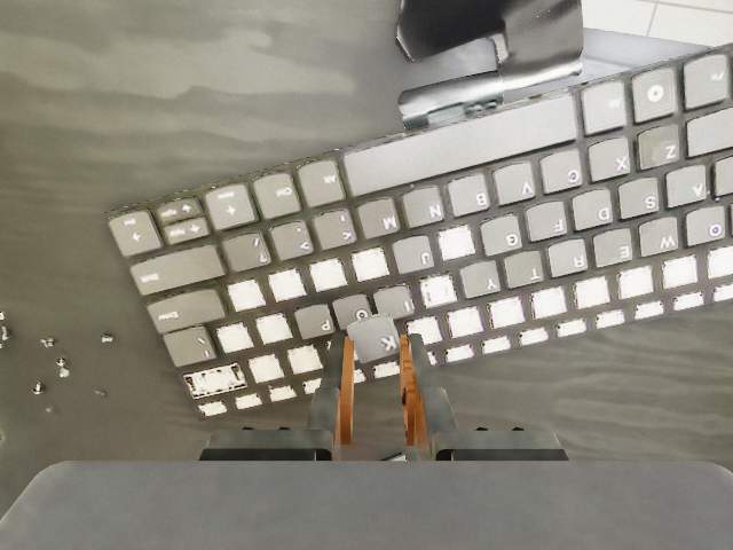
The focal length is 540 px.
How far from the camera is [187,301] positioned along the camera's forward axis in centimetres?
23.9

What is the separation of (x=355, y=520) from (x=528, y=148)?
16.8cm

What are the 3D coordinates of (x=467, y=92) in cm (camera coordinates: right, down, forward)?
(3.9, -7.0, 20.8)

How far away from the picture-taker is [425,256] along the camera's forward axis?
229 millimetres

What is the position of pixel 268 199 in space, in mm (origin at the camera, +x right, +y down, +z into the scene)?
(-40, -31, 222)

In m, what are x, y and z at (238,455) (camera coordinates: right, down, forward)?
(-0.026, 0.036, 0.109)

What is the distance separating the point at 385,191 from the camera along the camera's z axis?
0.222 m

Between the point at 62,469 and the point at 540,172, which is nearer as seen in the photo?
the point at 62,469

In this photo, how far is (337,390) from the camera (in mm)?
143

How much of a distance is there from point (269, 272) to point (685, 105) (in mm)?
179

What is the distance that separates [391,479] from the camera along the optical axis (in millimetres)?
97

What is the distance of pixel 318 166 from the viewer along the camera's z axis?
0.216m

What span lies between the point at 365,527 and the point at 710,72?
0.686 ft

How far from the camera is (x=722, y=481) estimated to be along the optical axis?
9.6 cm

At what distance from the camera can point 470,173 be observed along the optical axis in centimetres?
21.9

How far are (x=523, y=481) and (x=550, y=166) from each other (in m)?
0.151

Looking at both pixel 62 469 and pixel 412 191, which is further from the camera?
pixel 412 191

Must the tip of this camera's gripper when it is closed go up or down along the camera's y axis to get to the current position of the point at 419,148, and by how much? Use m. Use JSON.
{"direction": "up", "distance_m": 0.077}

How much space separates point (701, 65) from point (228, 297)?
0.210m

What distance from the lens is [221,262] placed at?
0.761 feet

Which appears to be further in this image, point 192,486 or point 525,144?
point 525,144

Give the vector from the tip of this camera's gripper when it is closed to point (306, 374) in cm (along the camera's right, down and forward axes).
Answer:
(-3.2, 2.0, 7.0)

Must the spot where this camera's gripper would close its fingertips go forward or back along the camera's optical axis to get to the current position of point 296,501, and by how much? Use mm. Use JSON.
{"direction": "back", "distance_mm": 92}

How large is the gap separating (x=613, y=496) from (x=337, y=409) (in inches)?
2.58

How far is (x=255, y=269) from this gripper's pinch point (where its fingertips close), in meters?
0.078
